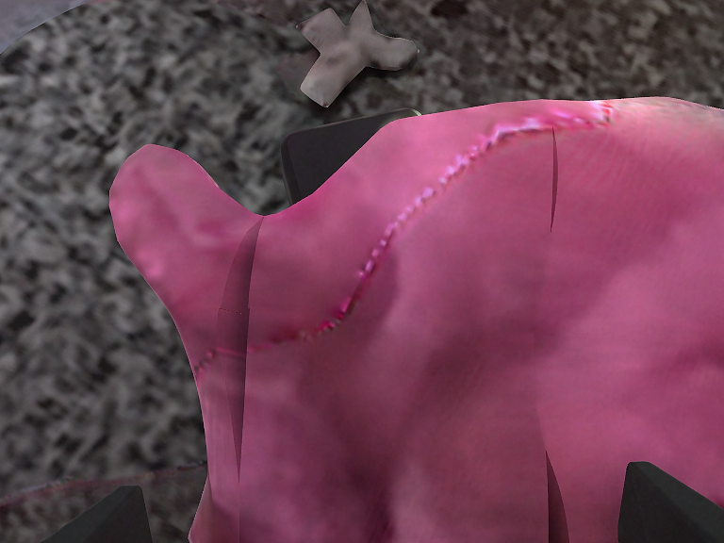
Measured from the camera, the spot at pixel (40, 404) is 11 inches away.
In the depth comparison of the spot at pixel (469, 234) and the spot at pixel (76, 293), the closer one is the spot at pixel (469, 234).
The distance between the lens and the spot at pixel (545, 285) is 6 inches.
